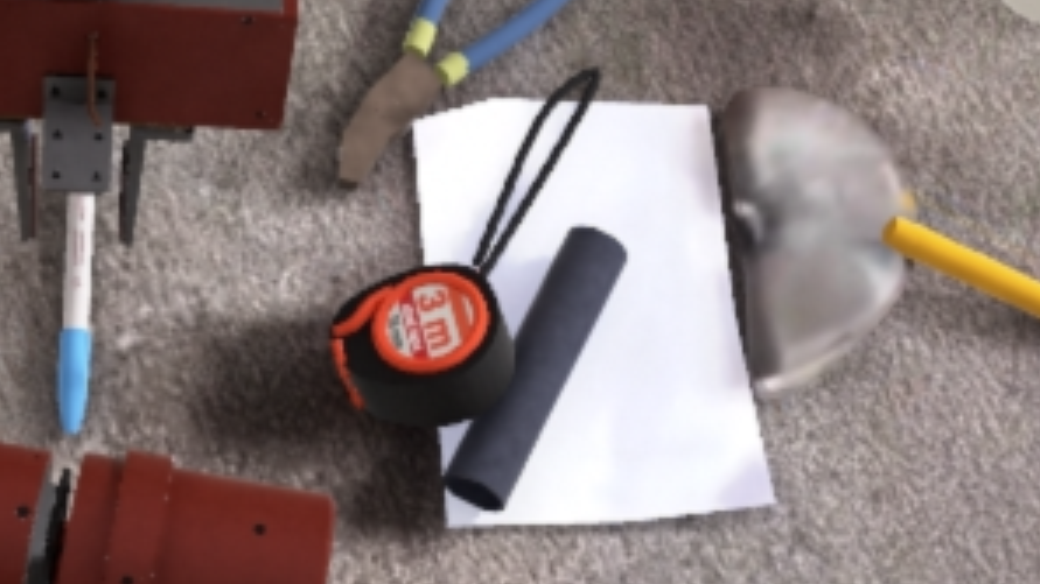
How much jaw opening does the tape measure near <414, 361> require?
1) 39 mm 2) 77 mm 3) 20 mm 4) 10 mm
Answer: 2
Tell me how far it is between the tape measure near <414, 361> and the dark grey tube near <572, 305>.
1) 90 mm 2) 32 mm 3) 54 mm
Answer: 1
